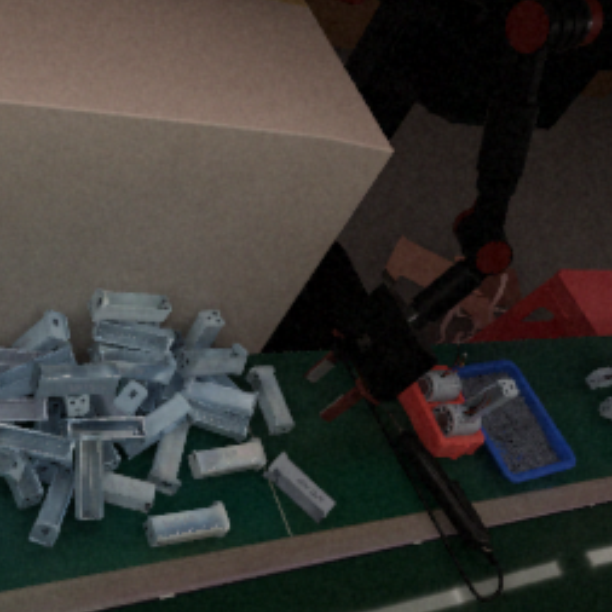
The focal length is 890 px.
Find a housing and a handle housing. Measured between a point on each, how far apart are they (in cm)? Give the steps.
Housing: pixel (286, 480), depth: about 123.2 cm
Handle housing: pixel (117, 310), depth: about 112.2 cm
Difference across the image: about 31.8 cm
Depth difference = 123.2 - 112.2 = 11.0 cm
Total distance = sqrt(difference across the image^2 + depth difference^2) = sqrt(31.8^2 + 11.0^2) = 33.6 cm
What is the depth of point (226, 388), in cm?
124.0
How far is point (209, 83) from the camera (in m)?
1.002
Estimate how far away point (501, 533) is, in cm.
135.0
